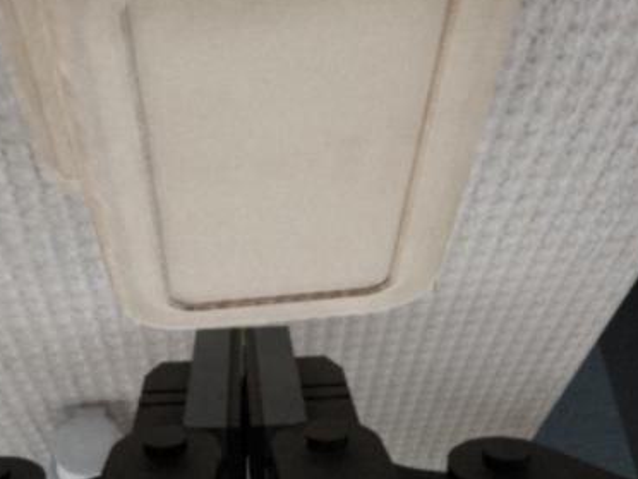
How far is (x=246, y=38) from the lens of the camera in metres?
0.19

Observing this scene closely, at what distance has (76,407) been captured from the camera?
0.46m

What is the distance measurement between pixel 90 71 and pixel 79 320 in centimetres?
21.6

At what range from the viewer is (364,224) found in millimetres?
250

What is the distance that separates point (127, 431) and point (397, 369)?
0.13 meters

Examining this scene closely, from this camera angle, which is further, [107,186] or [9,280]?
[9,280]

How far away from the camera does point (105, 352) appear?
1.366 feet

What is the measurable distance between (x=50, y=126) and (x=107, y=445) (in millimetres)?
206

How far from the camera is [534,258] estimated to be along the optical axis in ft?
1.29

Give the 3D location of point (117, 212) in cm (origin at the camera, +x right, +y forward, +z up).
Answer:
(-4.3, 22.8, 0.6)

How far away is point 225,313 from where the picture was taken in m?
0.28

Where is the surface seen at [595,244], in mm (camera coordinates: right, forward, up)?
(99, 391, -2)

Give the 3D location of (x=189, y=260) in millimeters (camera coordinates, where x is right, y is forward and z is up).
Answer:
(-31, 254, -5)

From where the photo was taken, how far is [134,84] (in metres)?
0.19

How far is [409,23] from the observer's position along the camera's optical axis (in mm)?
191

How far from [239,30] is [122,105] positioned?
27 mm

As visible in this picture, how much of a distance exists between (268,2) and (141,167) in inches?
1.95

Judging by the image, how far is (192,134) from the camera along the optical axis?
0.691ft

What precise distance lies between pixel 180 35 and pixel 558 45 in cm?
13.6
